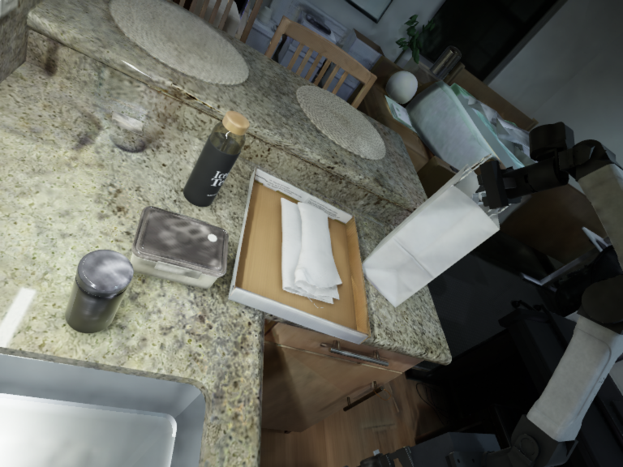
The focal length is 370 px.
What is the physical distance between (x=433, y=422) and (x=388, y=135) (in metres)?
1.534

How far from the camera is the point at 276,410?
1.258 meters

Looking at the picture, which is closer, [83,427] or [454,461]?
[83,427]

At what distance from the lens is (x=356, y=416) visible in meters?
1.758

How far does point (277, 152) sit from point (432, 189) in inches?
77.31

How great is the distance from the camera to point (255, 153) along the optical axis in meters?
1.049

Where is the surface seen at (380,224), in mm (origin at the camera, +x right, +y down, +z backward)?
(229, -28, -1246)

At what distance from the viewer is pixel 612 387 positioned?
158.6 centimetres

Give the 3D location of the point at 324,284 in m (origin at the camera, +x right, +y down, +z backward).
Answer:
(0.031, 0.118, -0.868)

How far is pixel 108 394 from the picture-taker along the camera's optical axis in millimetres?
616

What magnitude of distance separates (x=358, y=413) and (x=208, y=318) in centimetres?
136.6

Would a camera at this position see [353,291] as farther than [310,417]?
No

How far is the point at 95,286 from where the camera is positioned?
475 mm

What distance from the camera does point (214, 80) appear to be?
3.268 ft

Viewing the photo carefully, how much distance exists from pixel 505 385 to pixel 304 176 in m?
1.651

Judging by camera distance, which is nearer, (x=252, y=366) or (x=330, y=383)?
(x=252, y=366)

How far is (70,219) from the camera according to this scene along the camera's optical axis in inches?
25.84
